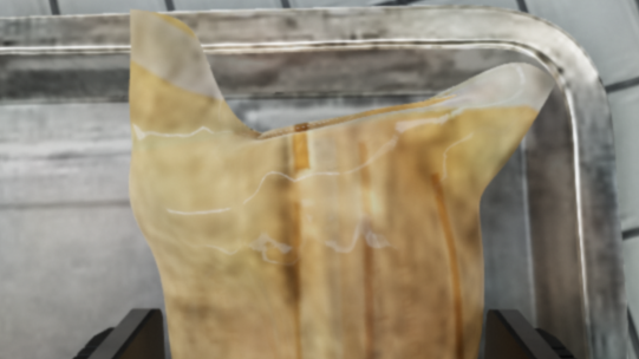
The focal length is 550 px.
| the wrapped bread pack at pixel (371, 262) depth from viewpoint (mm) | 115 |
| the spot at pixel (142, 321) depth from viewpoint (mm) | 133 |
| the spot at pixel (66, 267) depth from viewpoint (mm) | 172 |
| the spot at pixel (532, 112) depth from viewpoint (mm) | 123 |
